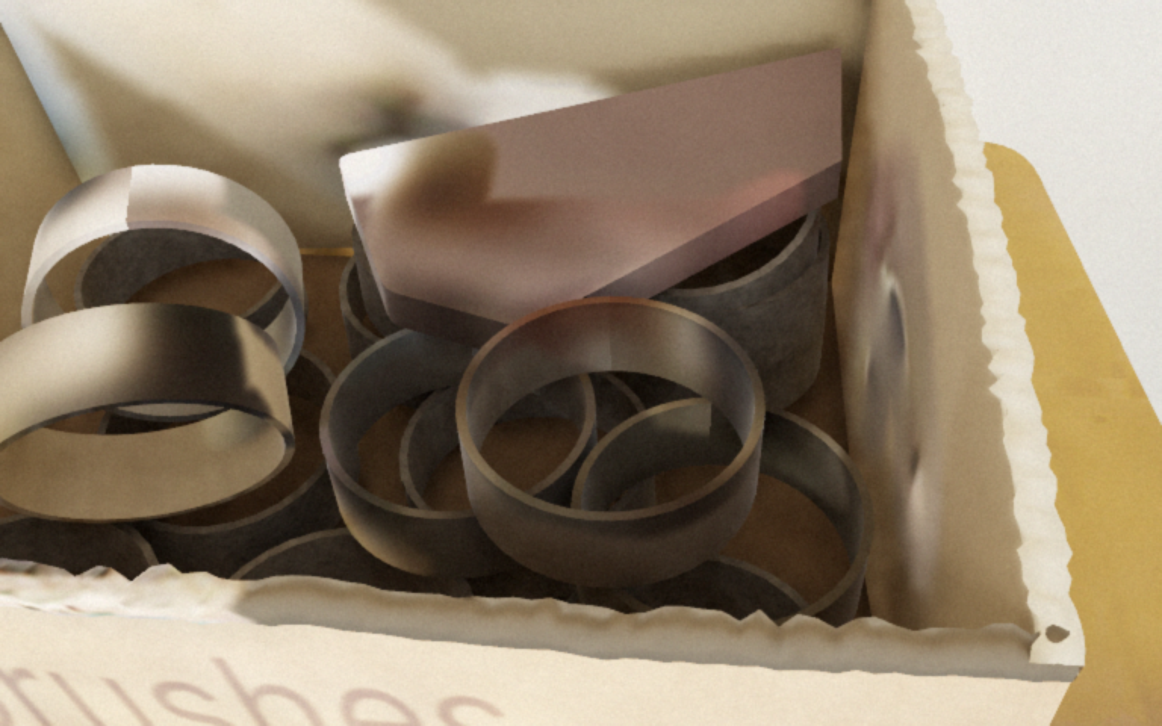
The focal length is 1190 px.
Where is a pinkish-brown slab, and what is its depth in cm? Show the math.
Location: (566, 197)
Endpoints: (369, 261), (841, 158)
Size in pixels = sqrt((841 - 369)^2 + (261 - 158)^2) = 483 px
True size: about 15.3 cm
Depth = focal length * true size / size in pixels = 1190 * 15.3 / 483 = 37.7 cm
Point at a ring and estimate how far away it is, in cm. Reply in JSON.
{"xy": [463, 555], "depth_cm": 33.9}
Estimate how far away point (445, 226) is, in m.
0.384
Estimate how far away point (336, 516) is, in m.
0.399
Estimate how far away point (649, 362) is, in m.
0.360
